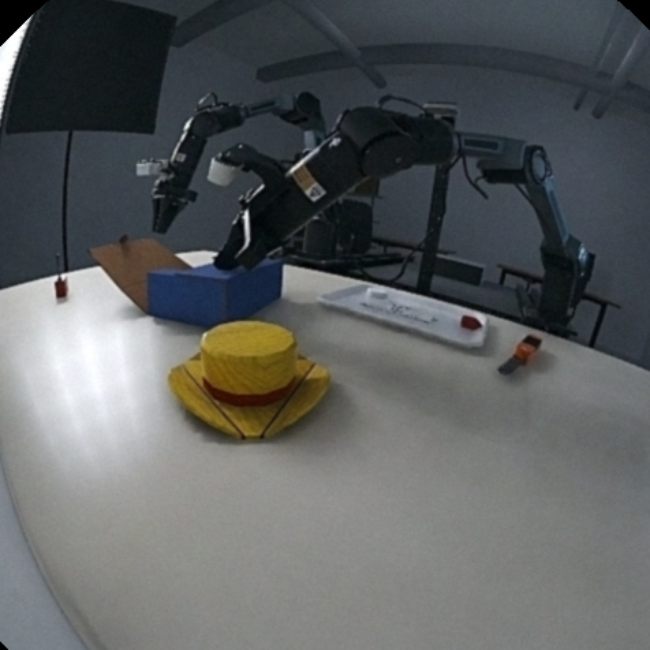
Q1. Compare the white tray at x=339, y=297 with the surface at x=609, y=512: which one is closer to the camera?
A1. surface at x=609, y=512

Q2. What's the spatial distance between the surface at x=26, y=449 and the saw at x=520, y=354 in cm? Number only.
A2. 50.0

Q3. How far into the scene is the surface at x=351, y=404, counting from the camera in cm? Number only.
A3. 23.1

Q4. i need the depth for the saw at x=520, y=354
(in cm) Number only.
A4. 33.9

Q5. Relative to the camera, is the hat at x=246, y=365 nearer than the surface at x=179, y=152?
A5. Yes

